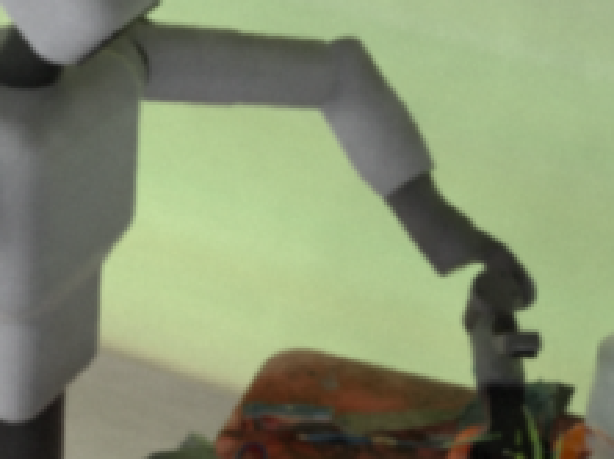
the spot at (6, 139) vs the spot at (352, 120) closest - the spot at (6, 139)
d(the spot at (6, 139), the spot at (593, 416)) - 0.8 m
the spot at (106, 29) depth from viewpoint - 2.1 m
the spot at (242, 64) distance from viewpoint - 2.4 m
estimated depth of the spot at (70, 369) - 2.3 m
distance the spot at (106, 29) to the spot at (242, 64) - 0.4 m
